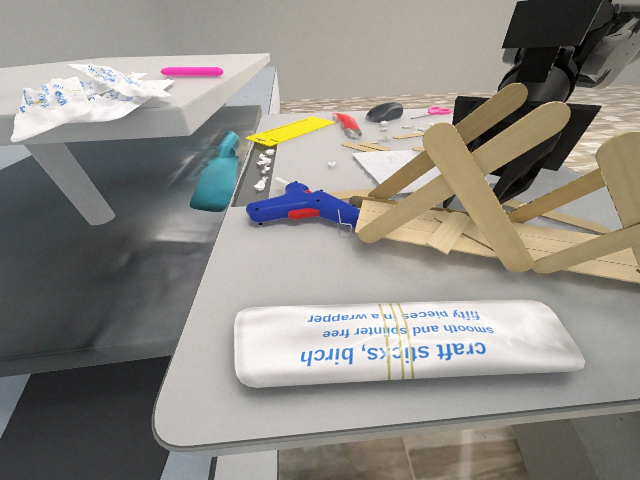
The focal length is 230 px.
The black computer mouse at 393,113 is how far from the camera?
Around 56.8 cm
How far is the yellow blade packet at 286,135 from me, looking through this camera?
Around 49.7 cm
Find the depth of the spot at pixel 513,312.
Around 15.6 cm
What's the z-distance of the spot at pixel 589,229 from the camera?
Around 24.4 cm
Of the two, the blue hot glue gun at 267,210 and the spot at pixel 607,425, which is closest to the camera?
The blue hot glue gun at 267,210
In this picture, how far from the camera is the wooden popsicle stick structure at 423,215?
Around 23.7 cm
